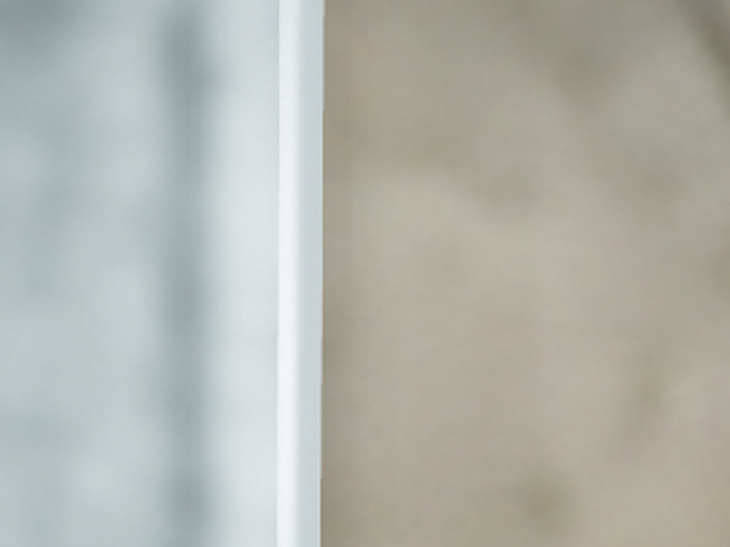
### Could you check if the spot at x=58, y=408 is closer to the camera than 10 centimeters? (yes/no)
yes

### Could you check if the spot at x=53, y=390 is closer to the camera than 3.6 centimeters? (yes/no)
no

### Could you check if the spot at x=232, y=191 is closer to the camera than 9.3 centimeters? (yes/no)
yes

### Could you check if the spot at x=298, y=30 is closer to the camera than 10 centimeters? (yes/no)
yes

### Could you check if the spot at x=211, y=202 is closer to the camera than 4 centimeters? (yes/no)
no

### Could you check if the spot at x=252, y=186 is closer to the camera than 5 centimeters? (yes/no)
no

